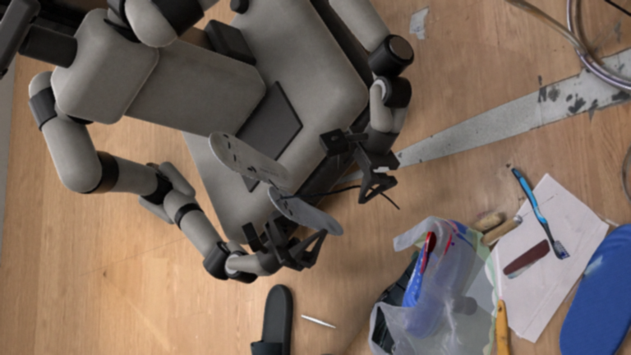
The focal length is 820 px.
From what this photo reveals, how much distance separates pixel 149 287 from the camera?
2323mm

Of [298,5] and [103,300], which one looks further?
[103,300]

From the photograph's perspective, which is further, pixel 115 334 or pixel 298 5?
pixel 115 334

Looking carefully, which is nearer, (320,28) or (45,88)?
(45,88)

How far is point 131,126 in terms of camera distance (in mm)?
2567

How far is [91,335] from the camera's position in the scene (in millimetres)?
2510

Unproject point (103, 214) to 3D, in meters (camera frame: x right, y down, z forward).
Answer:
(-0.673, 0.119, 2.595)

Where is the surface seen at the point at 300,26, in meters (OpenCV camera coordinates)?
(-0.032, -0.320, 1.736)

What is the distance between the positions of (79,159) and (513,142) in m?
0.821

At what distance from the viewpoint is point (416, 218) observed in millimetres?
1648

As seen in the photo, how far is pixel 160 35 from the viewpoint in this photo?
1.387m

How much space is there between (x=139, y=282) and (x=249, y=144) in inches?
31.14

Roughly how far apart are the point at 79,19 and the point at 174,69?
0.662 ft

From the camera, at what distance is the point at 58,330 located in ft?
8.762

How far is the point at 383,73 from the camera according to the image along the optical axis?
141.8 cm

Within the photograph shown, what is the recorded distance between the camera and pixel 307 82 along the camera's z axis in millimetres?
1679

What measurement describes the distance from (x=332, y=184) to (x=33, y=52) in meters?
0.663
